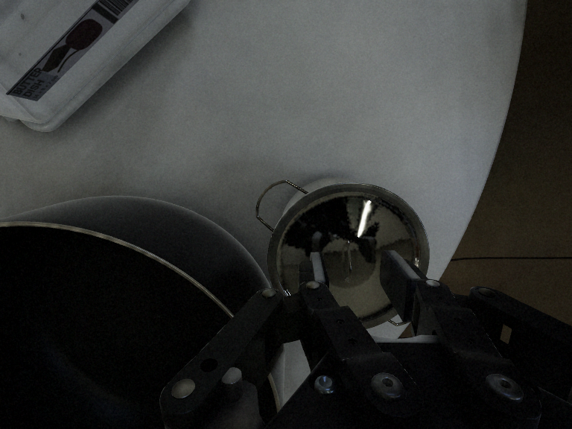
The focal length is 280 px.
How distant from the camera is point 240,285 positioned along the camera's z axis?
6.51 inches

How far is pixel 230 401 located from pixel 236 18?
228 millimetres

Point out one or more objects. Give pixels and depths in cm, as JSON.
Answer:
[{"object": "tall small steel pot", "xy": [341, 186], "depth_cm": 16.2}, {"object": "translucent plastic tray", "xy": [162, 18], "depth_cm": 18.3}]

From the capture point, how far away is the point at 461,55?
0.203m

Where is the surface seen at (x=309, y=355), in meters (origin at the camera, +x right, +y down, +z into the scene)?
(0.009, 0.053, 0.106)

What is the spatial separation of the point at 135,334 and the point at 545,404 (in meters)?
0.294

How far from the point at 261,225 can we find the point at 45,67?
0.557ft

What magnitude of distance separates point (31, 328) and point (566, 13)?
1369 millimetres

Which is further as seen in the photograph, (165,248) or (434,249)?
(434,249)

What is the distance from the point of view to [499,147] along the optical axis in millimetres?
918

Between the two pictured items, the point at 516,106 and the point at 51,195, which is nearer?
the point at 51,195

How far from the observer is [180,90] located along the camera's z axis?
21.4 cm

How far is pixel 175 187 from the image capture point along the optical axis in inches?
9.17

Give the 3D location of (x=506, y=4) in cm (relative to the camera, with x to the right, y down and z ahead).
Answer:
(15.3, -14.6, 19.5)

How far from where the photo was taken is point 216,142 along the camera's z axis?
22.3 cm

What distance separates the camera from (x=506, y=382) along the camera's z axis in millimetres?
61

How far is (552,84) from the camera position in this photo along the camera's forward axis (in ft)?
2.840

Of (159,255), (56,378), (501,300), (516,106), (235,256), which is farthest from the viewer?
(516,106)
